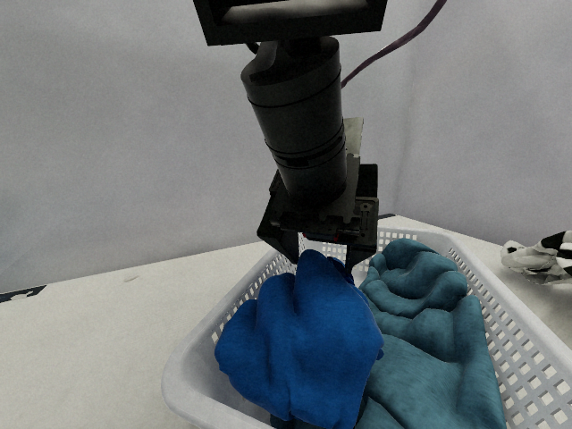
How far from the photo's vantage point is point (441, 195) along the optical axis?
26.85 inches

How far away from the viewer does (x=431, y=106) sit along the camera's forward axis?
2.215 feet

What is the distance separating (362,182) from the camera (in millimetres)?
213

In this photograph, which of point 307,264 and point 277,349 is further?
point 307,264

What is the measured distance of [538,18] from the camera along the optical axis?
0.45 m

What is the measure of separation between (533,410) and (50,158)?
2.576 feet

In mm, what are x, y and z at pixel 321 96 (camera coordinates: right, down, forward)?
(19, -63, 109)

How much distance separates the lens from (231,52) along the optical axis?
475 millimetres

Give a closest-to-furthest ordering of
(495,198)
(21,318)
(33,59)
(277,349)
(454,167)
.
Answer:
(277,349), (21,318), (33,59), (495,198), (454,167)

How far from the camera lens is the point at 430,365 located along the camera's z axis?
19.8cm

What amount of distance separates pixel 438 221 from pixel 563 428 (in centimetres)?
68.9

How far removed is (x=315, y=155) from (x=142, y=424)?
0.29 m

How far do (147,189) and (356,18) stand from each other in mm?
529

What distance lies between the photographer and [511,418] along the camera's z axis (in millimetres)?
152

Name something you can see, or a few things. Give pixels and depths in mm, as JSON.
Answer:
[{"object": "blue cloth", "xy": [290, 351], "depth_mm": 144}, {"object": "white plastic basket", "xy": [530, 327], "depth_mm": 163}]

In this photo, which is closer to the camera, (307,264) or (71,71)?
(307,264)

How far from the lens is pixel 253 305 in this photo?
0.655 ft

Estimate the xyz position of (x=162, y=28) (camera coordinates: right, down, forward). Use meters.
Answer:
(-0.253, -0.380, 0.416)
